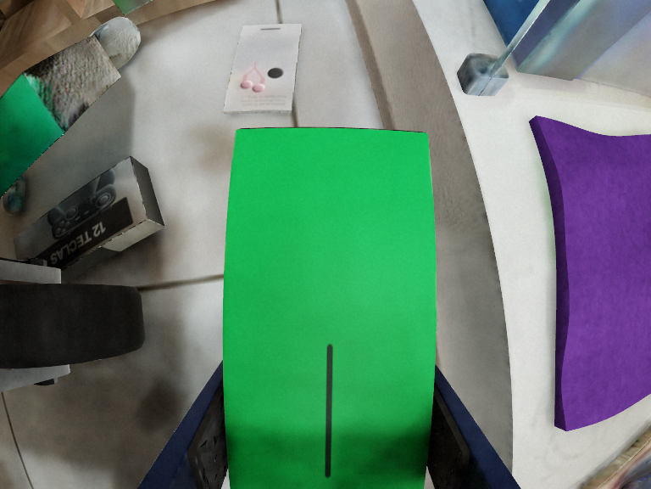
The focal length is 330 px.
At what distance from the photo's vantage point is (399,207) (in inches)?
3.72

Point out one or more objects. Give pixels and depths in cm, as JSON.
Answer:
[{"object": "game controller box", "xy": [95, 215], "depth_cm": 25.8}, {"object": "white card", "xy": [275, 53], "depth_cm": 31.3}]

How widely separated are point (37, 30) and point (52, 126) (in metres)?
0.31

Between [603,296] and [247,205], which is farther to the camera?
[603,296]

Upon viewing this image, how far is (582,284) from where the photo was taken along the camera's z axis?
119 mm

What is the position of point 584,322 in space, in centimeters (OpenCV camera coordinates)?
(11.8, 3.5, 11.6)

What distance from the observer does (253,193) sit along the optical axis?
0.10 meters

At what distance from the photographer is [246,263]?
92 mm

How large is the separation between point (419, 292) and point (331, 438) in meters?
0.05

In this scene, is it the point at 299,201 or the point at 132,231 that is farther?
the point at 132,231

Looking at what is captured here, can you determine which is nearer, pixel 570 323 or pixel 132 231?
pixel 570 323

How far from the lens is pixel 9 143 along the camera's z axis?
164mm

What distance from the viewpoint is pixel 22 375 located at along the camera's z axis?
13.4 cm

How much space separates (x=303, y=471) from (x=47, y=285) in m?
0.16

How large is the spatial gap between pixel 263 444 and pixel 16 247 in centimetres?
36.8

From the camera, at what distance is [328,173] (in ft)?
0.31

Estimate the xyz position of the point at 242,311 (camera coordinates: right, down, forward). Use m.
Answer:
(-0.023, 0.019, 0.090)

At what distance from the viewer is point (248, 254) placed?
9.2cm
